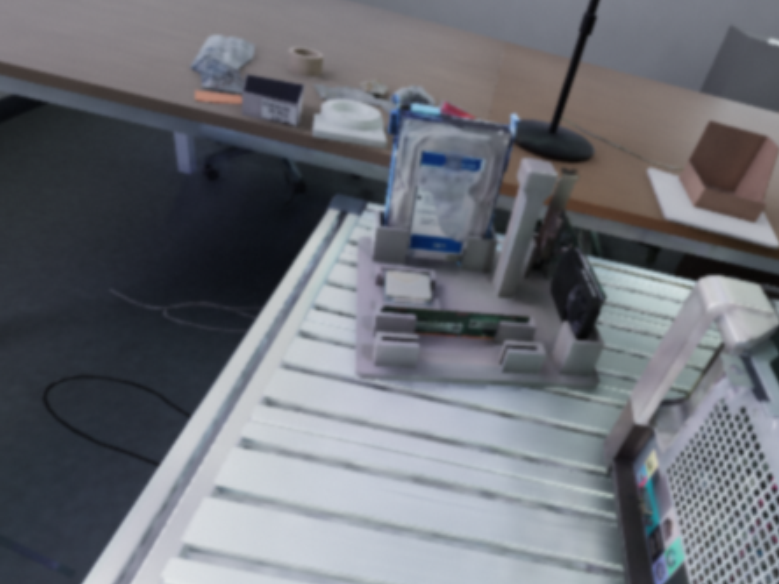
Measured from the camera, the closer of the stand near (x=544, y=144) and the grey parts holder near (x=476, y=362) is the grey parts holder.
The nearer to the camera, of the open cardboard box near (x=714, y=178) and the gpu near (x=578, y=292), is the gpu.
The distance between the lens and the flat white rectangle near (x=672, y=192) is forty-four inches.
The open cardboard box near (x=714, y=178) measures six inches across.
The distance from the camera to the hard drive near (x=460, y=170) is twenty-one inches.
